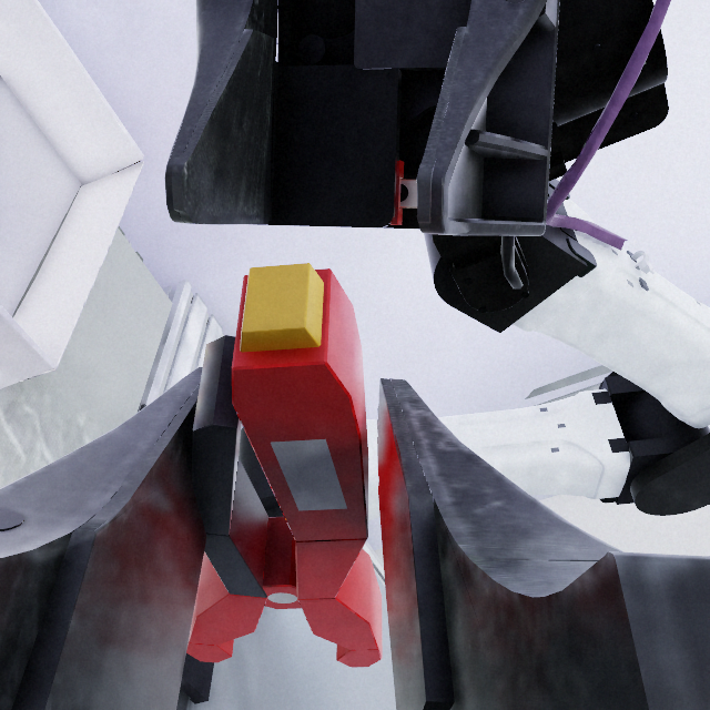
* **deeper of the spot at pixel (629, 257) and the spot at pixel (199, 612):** the spot at pixel (629, 257)
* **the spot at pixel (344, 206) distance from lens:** 26 cm
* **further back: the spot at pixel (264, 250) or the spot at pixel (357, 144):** the spot at pixel (264, 250)
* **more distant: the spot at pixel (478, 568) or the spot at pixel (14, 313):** the spot at pixel (14, 313)
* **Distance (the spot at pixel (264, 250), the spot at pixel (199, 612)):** 65 cm
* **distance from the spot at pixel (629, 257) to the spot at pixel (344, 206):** 23 cm
